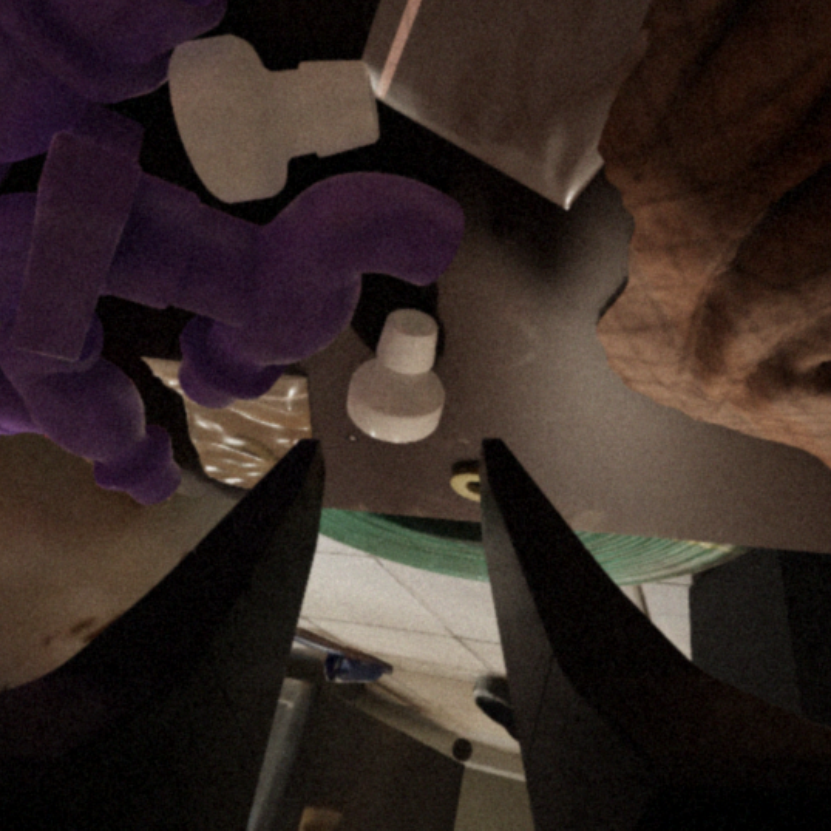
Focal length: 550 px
How far is point (x=604, y=257) from the end of the gripper fingers? -> Estimated at 5.8 centimetres.
Sideways adjustment for the purple plastic tap at (x=98, y=407)? -> Should be 8.9 centimetres left.
What's the distance from the claw tips to the white nozzle at (x=235, y=94)? -> It's 7.1 centimetres.
Are my finger tips less than 11 centimetres off from point (x=206, y=54)? -> yes
